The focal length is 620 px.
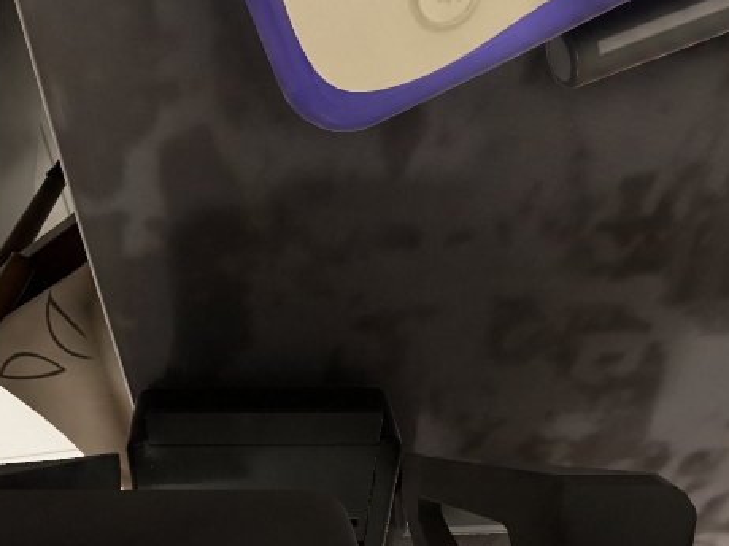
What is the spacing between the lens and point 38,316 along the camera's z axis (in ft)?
1.436

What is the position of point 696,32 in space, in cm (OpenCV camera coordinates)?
(6.2, -4.7, 14.0)

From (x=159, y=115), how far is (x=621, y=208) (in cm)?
11.8

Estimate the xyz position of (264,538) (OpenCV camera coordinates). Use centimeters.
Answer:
(-1.3, 3.3, 7.5)

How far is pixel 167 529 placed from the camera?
0.077 meters

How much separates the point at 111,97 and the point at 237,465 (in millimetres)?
100

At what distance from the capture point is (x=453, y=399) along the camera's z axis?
198 mm

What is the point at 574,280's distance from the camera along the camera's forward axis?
0.183 metres

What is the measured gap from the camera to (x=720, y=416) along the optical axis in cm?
22.0

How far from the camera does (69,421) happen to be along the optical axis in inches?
18.90

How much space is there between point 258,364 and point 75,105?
0.285 ft

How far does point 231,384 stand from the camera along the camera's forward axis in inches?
7.08

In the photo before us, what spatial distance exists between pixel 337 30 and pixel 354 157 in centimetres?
4.0

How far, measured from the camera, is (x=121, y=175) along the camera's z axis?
5.61 inches

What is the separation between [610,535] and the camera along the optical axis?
0.328ft

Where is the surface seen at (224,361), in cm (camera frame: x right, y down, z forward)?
(-4.2, 2.6, 17.5)

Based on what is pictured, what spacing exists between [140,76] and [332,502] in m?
0.101
